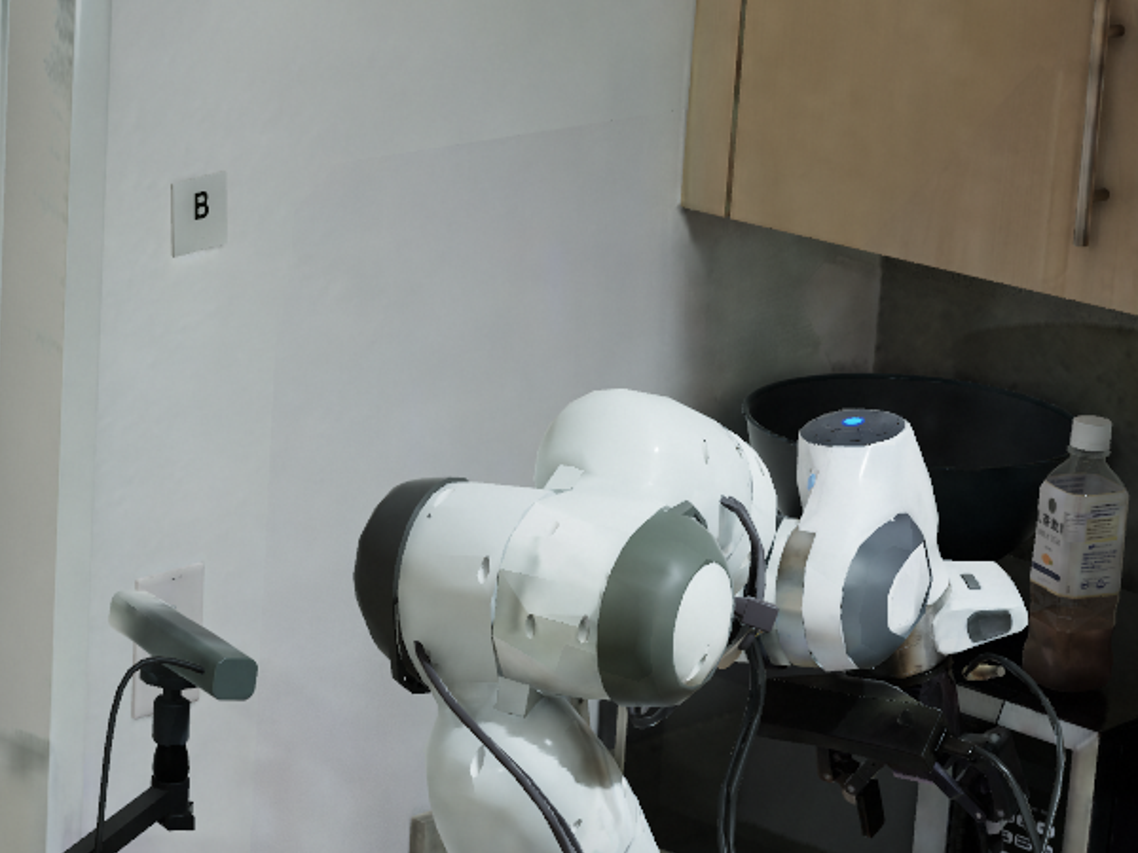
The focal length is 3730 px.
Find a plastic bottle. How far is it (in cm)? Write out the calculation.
Position in the image: (1087, 560)
Edge pixels: (1032, 565), (1120, 574)
Apparent size = √((1120 - 1032)² + (574 - 565)²) = 88 px
True size ≈ 6.8 cm
Depth = focal length · true size / apparent size = 3730 · 6.8 / 88 = 288.2 cm
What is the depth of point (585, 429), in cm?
209.8
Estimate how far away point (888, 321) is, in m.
3.402
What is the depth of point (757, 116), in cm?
309.5
